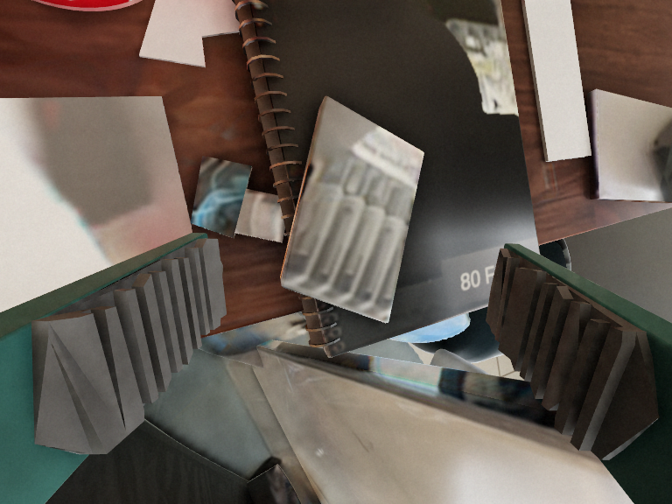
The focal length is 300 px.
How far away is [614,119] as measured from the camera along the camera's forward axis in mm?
227

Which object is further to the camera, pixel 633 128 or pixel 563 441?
pixel 633 128

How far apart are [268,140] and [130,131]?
62 millimetres

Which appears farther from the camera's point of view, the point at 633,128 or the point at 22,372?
the point at 633,128

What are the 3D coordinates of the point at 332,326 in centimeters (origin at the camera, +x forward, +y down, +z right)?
(15.8, 4.0, 0.0)

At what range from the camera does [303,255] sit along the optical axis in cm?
13.8

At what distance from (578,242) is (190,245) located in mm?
1214

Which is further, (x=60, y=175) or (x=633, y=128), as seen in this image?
(x=633, y=128)

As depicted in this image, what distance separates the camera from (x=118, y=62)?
0.15 metres

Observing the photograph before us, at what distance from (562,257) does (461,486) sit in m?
0.61

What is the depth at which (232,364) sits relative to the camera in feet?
1.54

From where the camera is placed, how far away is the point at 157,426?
444mm

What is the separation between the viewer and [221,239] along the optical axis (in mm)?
163

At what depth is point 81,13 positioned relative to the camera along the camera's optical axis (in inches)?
5.90

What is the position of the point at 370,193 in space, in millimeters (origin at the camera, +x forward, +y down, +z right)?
(146, -29, 18)

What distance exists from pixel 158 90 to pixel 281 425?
0.48 meters

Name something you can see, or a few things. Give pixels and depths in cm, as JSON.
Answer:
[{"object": "silver-beige square slab", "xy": [632, 166], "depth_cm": 23.2}, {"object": "small grey-blue rectangle", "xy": [229, 182], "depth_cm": 15.6}, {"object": "small whitish rectangle", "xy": [257, 211], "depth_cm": 15.5}, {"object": "grey rectangular block", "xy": [364, 227], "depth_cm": 14.5}, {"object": "long white slab", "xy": [557, 41], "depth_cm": 21.8}]

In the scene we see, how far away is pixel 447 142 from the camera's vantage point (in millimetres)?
176
